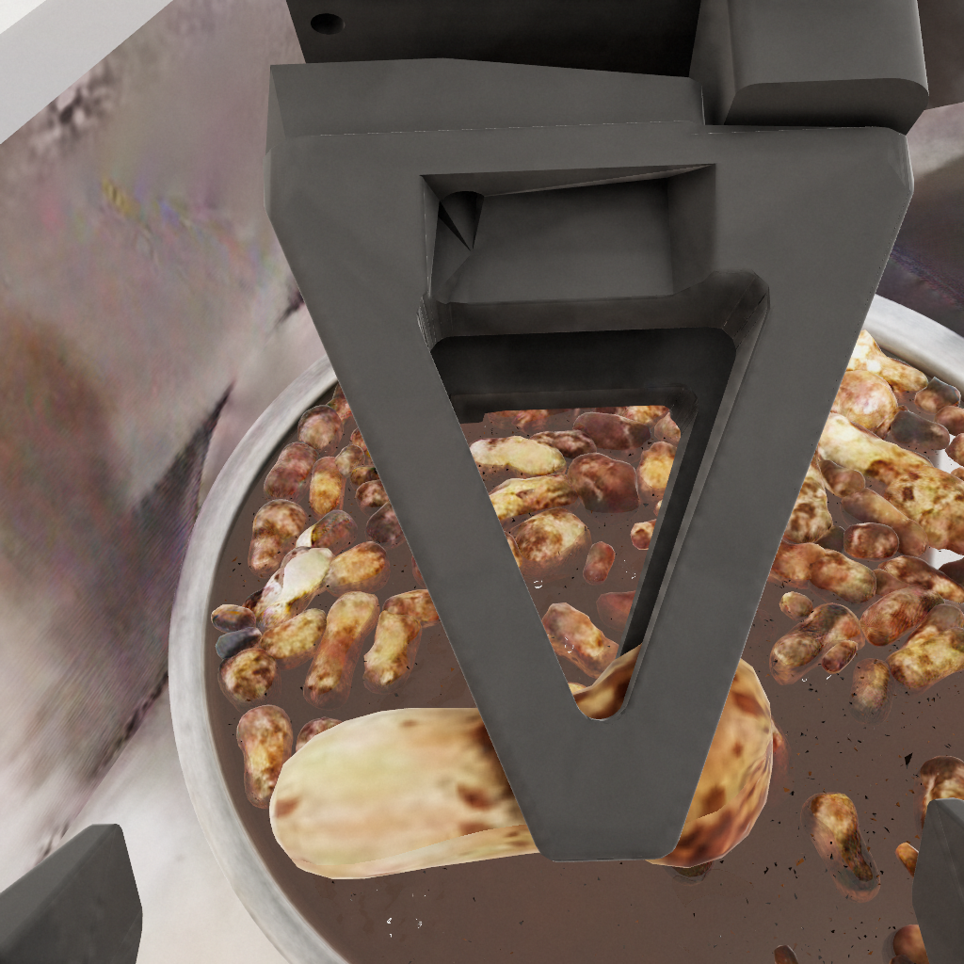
How distant is the spot at <891, 171> from the gripper fingertips? Use millimetres. Digits only.
Answer: 78
Figure out the three-component gripper-frame offset to the spot at <701, 451>. Use millimetres.
Answer: right 26, up 21, forward 53
Measure the gap from the fingertips to the spot at <670, 701>. Use millimetres. Digits only.
Answer: 22
